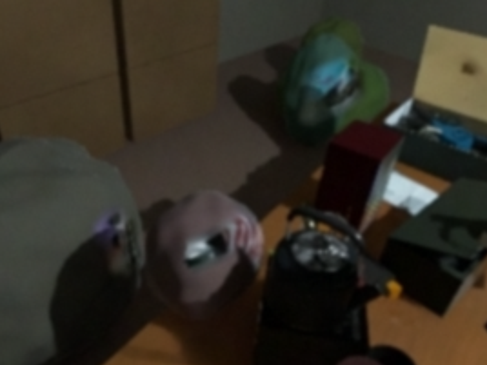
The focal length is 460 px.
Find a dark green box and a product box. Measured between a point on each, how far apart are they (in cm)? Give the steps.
Dark green box: pixel (460, 206), depth ≈ 105.8 cm
Product box: pixel (369, 149), depth ≈ 104.9 cm
Gap in the image plane ≈ 25.0 cm
Depth gap = 105.8 − 104.9 = 0.9 cm
Straight-line distance = √(gap in the image plane² + depth gap²) = √(25.0² + 0.9²) = 25.0 cm
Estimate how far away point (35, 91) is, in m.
1.901
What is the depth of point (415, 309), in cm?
100.7
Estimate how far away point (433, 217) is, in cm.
103.9
